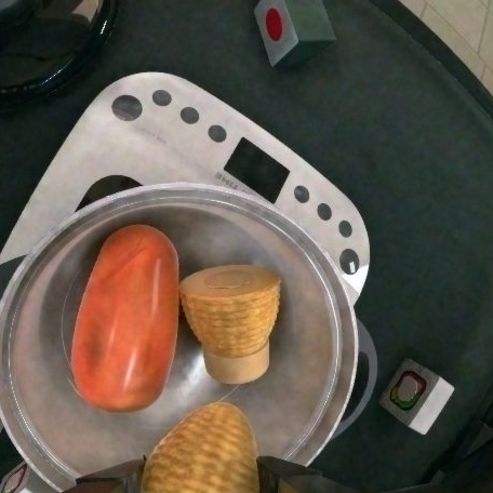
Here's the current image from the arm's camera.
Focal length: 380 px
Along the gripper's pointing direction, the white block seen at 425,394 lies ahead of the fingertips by 3.3 inches.
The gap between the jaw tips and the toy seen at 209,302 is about 2.4 inches.
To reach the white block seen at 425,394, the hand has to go right.
